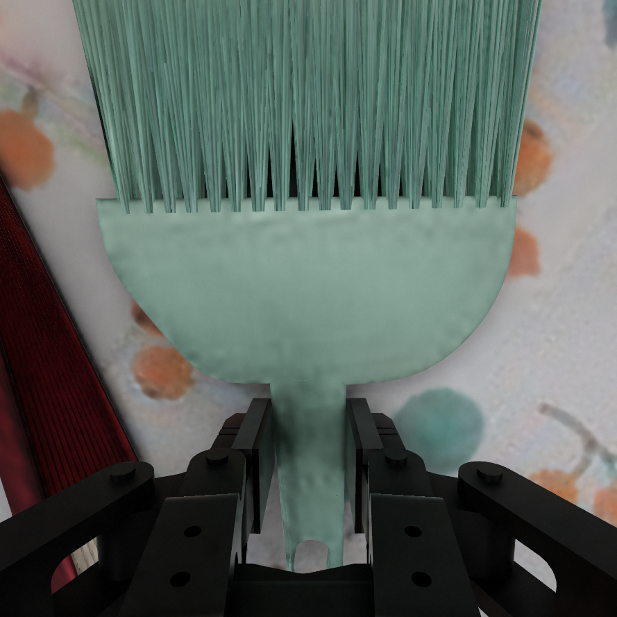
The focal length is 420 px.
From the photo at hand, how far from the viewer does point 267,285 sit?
0.12 metres

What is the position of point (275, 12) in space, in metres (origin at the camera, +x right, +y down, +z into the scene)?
(-0.008, -0.075, 0.108)

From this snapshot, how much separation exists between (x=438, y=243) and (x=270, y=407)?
0.223 ft

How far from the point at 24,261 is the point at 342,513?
0.431 feet

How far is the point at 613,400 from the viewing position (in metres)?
0.15

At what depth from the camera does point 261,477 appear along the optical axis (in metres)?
0.11

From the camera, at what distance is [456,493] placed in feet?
0.29

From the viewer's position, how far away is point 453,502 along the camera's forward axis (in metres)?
0.09

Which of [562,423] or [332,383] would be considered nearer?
[332,383]

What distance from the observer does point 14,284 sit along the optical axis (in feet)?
0.45

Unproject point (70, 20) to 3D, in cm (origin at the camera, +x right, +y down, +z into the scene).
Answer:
(-7.6, -9.2, 13.7)

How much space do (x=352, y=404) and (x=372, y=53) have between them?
0.318 ft

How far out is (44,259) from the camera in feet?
0.49

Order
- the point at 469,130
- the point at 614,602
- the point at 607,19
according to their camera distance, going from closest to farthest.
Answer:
the point at 614,602 → the point at 469,130 → the point at 607,19

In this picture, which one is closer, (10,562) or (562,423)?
(10,562)

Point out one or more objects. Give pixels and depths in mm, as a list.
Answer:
- light green small brush (339, 62): 111 mm

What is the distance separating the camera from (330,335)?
124 millimetres

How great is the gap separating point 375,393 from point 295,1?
12.2 centimetres
